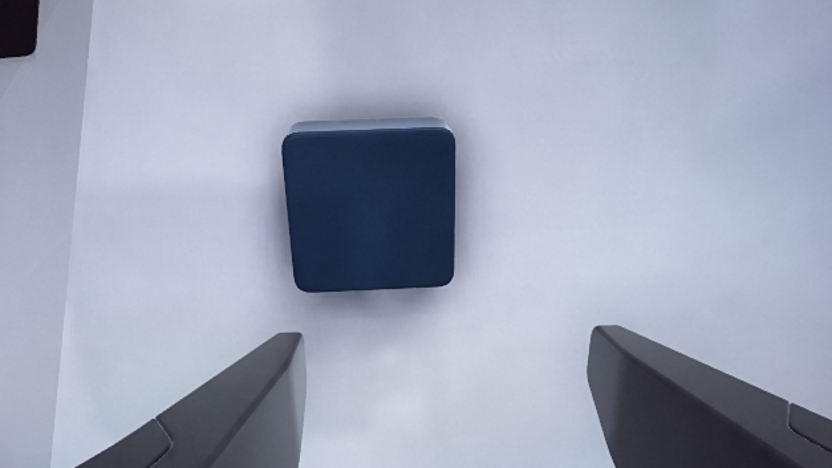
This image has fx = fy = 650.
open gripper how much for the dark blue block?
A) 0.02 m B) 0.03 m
B) 0.03 m
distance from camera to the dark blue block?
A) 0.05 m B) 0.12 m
B) 0.12 m
